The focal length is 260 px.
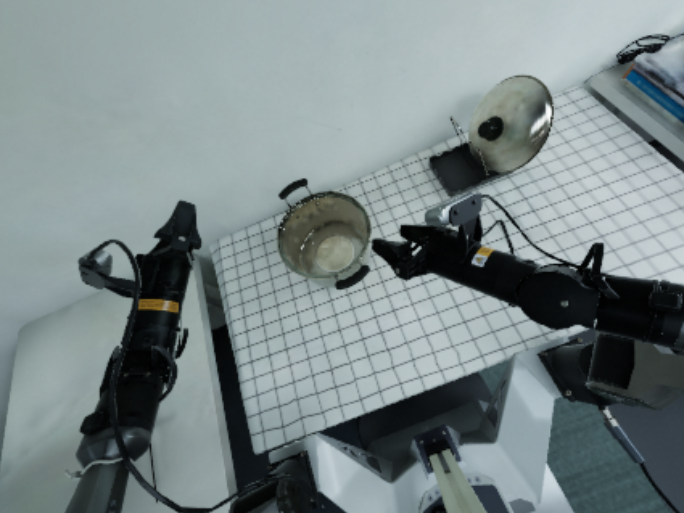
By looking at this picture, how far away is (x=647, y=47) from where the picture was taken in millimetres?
671

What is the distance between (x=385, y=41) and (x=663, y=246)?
753 mm

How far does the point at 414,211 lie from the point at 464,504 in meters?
0.60

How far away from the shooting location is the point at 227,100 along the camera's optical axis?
48.7cm

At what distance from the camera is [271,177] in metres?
0.68

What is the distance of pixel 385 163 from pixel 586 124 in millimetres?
566

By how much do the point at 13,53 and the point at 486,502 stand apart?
1.01m

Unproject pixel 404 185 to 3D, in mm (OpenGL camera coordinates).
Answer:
(187, 209, -756)

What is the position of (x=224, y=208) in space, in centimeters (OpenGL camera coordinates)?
(-31.4, 13.3, -71.5)

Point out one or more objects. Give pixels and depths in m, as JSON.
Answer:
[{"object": "black bundled cable", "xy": [634, 53], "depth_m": 0.698}, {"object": "black rack", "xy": [456, 177], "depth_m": 0.729}, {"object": "silver pot lid", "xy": [522, 108], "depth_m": 0.562}]

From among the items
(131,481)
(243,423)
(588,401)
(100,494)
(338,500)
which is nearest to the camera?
(100,494)

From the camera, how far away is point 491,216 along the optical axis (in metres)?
0.67

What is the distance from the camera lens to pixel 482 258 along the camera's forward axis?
306 millimetres

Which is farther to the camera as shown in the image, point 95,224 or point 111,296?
point 111,296

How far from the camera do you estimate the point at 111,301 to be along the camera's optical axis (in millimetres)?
816

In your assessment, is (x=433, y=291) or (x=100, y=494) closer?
(x=100, y=494)

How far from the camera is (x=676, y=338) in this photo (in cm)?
20.0

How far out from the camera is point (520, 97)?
0.56 metres
